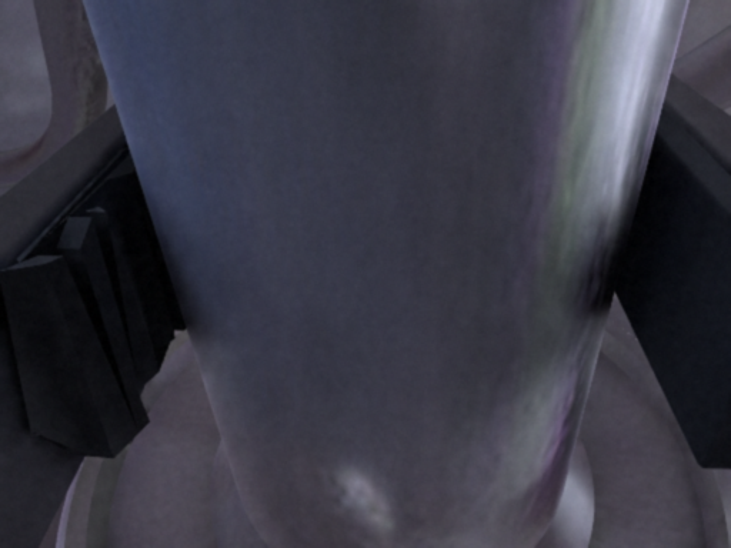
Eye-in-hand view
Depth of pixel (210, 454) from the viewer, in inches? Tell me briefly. 4.1 in.
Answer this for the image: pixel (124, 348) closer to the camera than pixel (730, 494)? yes
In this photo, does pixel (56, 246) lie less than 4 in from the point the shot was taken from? yes
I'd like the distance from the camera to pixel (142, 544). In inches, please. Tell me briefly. That's 3.6 in.
